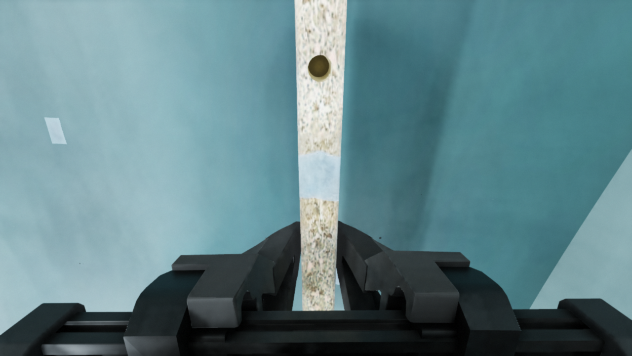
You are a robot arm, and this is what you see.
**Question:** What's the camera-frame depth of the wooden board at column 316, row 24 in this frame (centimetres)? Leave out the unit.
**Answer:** 8.4

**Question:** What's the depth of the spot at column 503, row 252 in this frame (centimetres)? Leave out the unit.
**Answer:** 22.2

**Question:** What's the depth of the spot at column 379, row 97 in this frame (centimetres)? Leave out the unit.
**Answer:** 17.5

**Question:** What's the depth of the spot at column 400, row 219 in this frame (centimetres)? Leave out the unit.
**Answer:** 21.1

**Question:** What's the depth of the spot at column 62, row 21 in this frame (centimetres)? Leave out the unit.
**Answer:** 15.9

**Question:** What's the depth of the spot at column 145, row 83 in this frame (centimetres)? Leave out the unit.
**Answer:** 17.3

